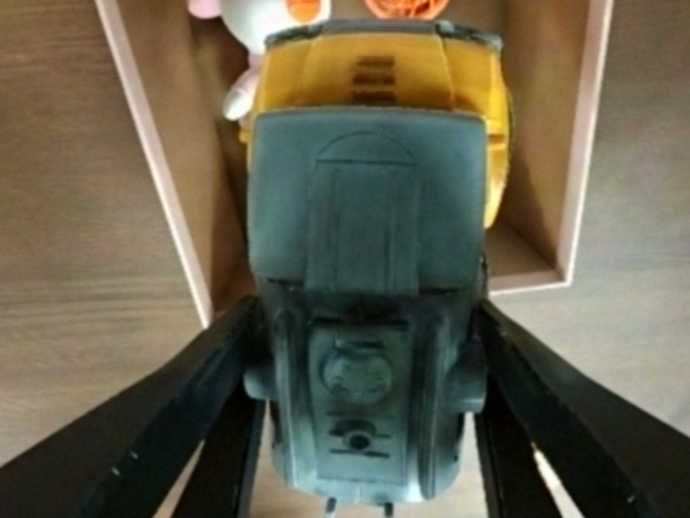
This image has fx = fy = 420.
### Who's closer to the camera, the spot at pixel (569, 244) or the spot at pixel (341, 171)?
the spot at pixel (341, 171)

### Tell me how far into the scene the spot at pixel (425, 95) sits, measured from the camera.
7.9 cm

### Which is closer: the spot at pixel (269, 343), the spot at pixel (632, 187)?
the spot at pixel (269, 343)

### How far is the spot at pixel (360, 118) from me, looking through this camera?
6.5 cm

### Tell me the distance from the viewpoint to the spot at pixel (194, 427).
5.8 cm

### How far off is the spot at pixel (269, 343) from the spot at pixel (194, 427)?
2.6 cm

